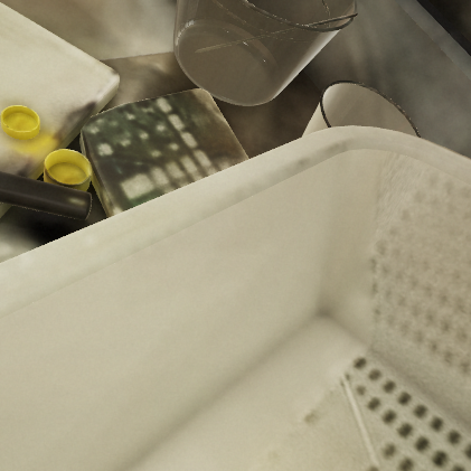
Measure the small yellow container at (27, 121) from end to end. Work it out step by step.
Actual size ≈ 2.8 cm
Edge pixels: (1, 122), (40, 122)
Size in the image = 40 − 1 = 39 px
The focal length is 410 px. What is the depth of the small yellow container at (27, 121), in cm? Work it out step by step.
Depth = focal length × actual size / size in the image = 410 × 2.8 / 39 = 29.4 cm
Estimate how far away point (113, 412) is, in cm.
21.5
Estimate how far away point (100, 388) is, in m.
0.201
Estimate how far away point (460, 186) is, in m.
0.253
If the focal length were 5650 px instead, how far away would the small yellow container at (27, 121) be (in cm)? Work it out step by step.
Depth = focal length × actual size / size in the image = 5650 × 2.8 / 39 = 405.6 cm
